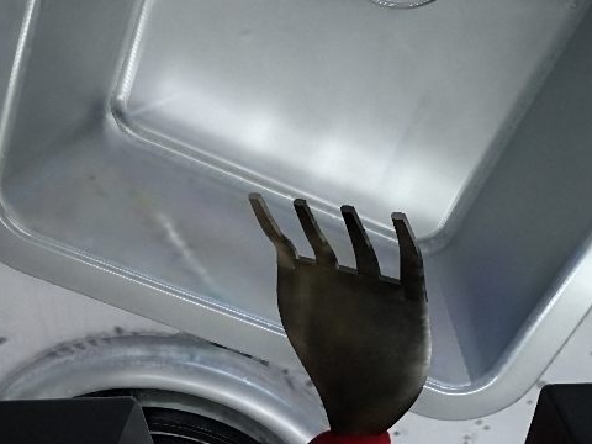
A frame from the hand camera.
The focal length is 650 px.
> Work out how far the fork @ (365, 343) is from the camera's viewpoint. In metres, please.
~0.114 m.
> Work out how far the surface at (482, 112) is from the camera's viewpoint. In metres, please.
~0.234 m.
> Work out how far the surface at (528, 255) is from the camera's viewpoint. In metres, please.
~0.201 m.
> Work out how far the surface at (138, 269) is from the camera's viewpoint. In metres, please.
~0.193 m.
